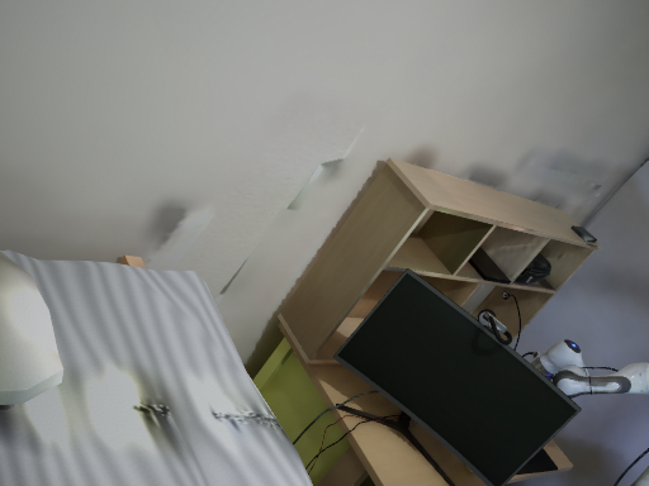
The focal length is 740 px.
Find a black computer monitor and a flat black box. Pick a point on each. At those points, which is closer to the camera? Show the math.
Black computer monitor: pixel (478, 382), depth ≈ 246.3 cm
Flat black box: pixel (478, 257), depth ≈ 303.4 cm
Depths: 246.3 < 303.4
Answer: black computer monitor
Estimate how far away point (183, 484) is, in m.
1.456
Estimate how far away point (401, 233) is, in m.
2.443
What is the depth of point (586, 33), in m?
2.654
